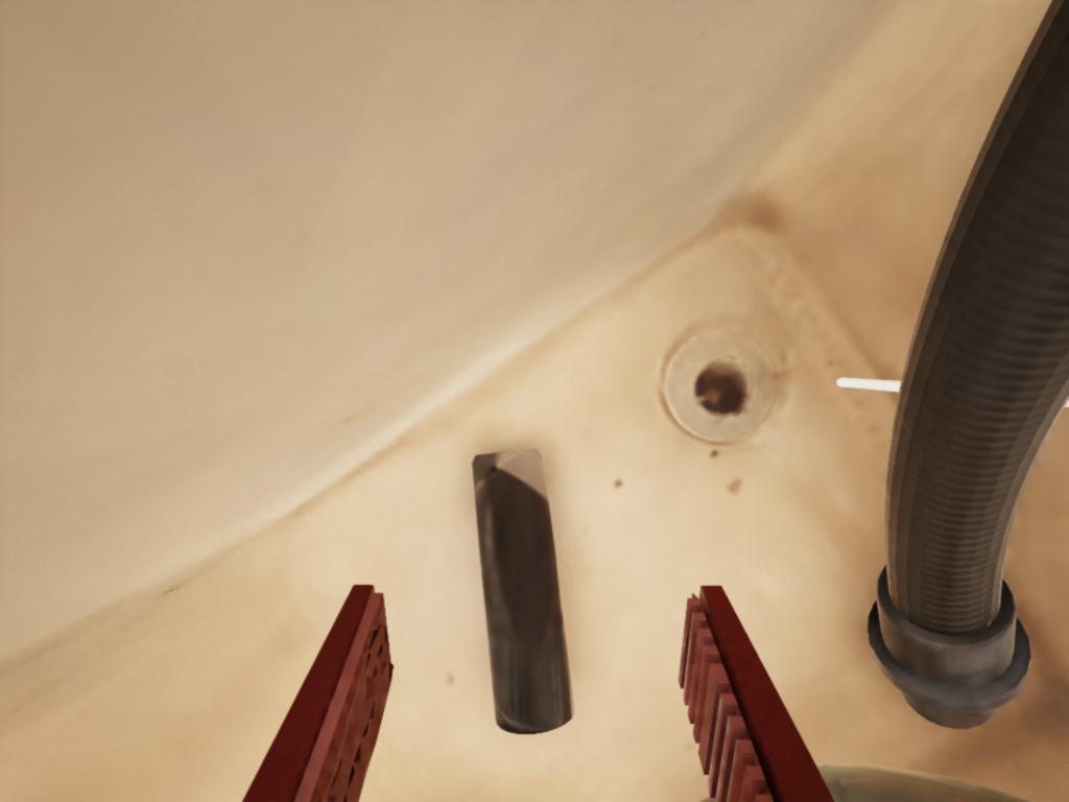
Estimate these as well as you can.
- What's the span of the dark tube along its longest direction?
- 4.5 inches
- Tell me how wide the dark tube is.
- 1.3 inches
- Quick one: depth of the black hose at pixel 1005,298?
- 4.9 inches
